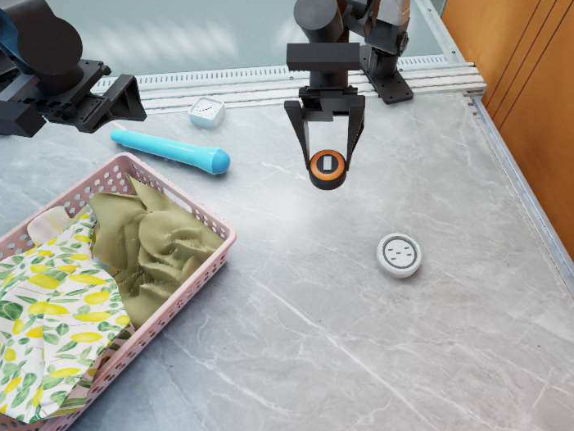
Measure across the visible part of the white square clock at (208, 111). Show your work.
Real size ≈ 6.5 cm
Opposite edges: (190, 107), (223, 116)
Apparent size = √((223 - 190)² + (116 - 107)²) = 34 px
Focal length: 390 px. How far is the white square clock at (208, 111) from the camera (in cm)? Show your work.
Depth = focal length · real size / apparent size = 390 · 6.5 / 34 = 74.6 cm
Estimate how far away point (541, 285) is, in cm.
63.0
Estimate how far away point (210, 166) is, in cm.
69.3
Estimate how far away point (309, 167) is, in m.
0.597
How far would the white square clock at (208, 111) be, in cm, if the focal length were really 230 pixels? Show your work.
Depth = focal length · real size / apparent size = 230 · 6.5 / 34 = 44.0 cm
